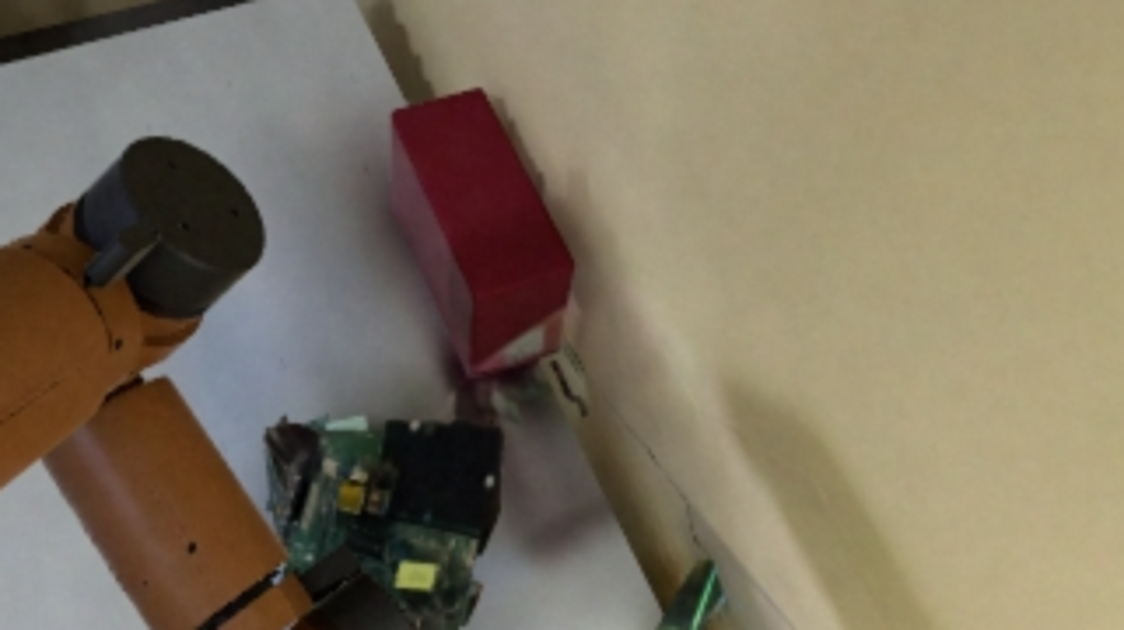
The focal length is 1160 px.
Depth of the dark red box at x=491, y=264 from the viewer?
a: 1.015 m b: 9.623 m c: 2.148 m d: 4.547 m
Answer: a: 1.015 m
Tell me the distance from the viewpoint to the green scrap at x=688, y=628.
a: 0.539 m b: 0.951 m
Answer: b: 0.951 m
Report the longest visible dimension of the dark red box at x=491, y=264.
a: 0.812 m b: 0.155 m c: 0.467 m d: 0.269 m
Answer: d: 0.269 m
